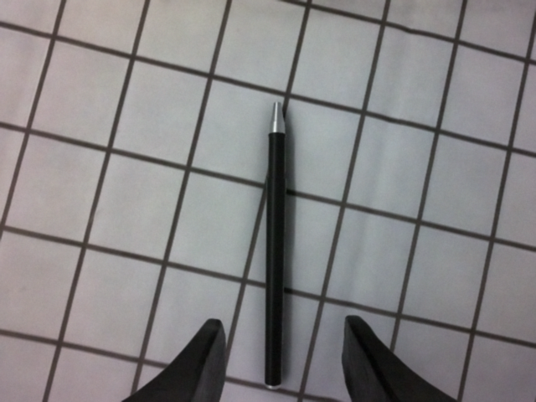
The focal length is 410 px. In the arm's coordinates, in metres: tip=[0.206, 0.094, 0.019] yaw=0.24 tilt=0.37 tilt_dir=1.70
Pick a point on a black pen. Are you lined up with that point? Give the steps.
Black pen: pixel (273, 342)
Where the gripper would land: (277, 322)
Offset right in the picture ≈ -0.002 m
Offset up in the picture ≈ -0.009 m
Picture right, in the arm's axes = (cos(yaw), sin(yaw)) = (cos(0.24), sin(0.24)) = (0.971, 0.238)
Picture up, in the arm's axes = (-sin(yaw), cos(yaw)) = (-0.238, 0.971)
Move = offset right × picture right + offset up × picture up = -0.002 × (0.971, 0.238) + (-0.009) × (-0.238, 0.971) = (0.000, -0.009) m
Target = tip + move = (0.206, 0.094) + (0.000, -0.009) = (0.206, 0.085) m
Distance to move = √(0.000² + (-0.009)²) = 0.009 m
Lined up (within 0.02 m)? 0.009 < 0.02, so yes
